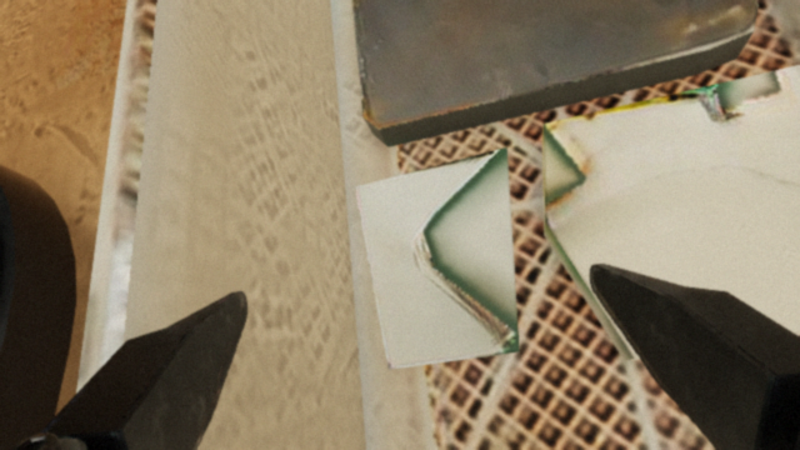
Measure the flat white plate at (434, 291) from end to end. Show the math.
Real size ≈ 11.9 cm
Opposite edges: (430, 167), (458, 359)
Size in pixels = √((458 − 430)² + (359 − 167)²) = 194 px
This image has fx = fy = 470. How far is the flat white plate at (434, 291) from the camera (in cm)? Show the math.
Distance from the camera = focal length × real size ÷ size in pixels = 470 × 11.9 ÷ 194 = 28.8 cm
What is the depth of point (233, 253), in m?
0.179
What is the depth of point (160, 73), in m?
0.161
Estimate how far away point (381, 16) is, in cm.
32.5
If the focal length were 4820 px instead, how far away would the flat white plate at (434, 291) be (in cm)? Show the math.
Distance from the camera = focal length × real size ÷ size in pixels = 4820 × 11.9 ÷ 194 = 295.7 cm
